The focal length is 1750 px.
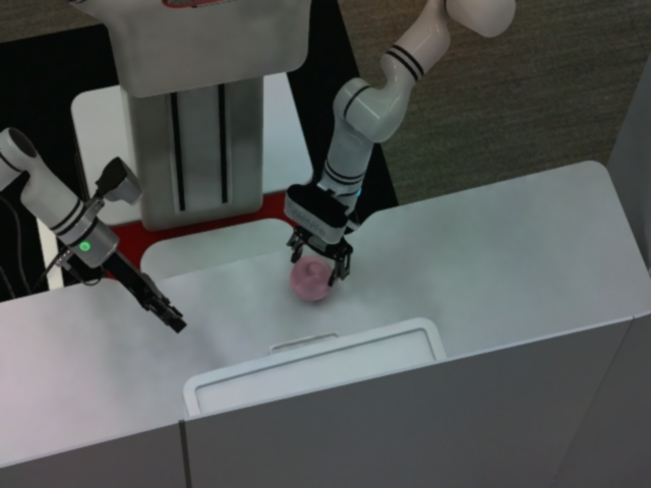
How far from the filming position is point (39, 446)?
8.209 feet

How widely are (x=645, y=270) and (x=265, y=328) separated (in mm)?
584

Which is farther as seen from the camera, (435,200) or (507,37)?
(507,37)

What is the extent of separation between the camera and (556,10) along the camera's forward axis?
146.94 inches

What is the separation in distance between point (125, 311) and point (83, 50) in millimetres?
1184

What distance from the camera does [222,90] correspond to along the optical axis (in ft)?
9.07

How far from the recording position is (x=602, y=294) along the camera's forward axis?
263.7cm

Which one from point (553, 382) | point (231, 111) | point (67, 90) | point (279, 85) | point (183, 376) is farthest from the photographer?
point (67, 90)

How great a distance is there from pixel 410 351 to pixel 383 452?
1.991 ft

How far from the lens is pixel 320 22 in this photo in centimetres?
369.7

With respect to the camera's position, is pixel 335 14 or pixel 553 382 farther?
pixel 335 14

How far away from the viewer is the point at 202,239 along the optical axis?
10.261ft

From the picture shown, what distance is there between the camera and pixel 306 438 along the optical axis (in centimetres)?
157.3

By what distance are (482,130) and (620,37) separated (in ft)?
1.25

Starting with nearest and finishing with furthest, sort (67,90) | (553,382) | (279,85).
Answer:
(553,382)
(279,85)
(67,90)

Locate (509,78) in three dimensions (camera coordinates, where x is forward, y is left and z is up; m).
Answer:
(3.655, -0.384, 0.345)

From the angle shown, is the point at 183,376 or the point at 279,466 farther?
the point at 183,376

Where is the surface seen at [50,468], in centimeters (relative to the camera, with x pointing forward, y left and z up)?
(146.3, 23.0, -18.8)

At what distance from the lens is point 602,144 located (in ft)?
11.80

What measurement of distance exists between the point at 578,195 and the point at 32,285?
3.956 ft

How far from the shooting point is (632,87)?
365.7cm

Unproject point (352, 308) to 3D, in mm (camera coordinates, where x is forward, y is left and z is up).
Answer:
(2612, -40, -96)

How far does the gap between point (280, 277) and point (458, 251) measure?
10.79 inches
